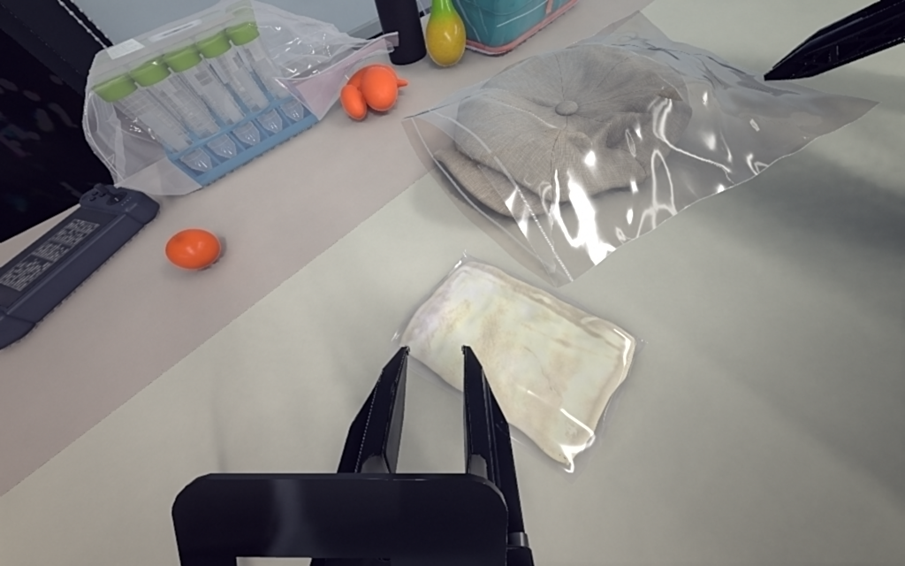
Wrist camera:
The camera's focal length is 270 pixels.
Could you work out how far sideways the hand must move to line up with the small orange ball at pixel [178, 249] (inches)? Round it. 10 to the left
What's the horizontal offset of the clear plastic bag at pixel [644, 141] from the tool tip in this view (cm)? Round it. 18 to the right
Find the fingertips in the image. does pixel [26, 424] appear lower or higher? Lower
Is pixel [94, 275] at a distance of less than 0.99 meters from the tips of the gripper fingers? Yes
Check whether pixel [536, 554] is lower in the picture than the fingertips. Yes
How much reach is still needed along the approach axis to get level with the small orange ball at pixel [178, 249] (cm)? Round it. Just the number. 14
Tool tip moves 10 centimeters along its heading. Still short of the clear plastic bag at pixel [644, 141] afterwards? Yes
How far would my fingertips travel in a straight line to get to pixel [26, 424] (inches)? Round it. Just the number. 15
